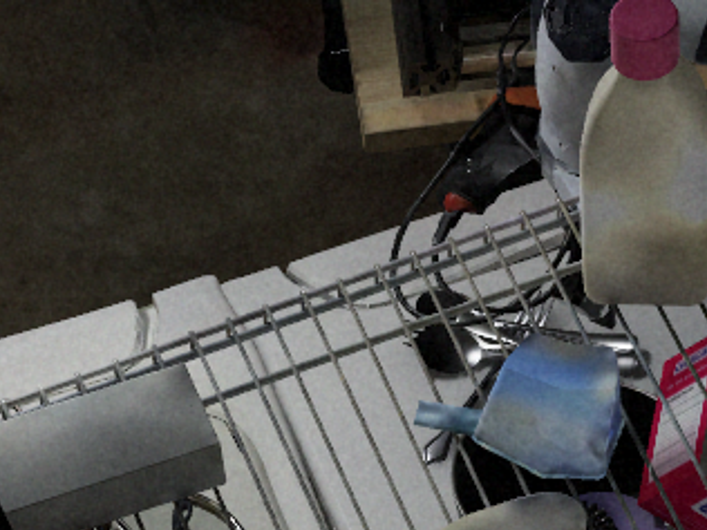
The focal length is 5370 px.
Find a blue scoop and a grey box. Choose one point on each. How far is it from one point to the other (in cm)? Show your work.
Blue scoop: at (553, 426), depth ≈ 324.9 cm
Grey box: at (48, 472), depth ≈ 322.2 cm
Gap in the image plane ≈ 30.4 cm
Depth gap = 324.9 − 322.2 = 2.7 cm
Total distance = √(gap in the image plane² + depth gap²) = √(30.4² + 2.7²) = 30.5 cm
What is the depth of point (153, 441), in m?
3.23
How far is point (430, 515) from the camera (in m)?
4.08
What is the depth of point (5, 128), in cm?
550.9
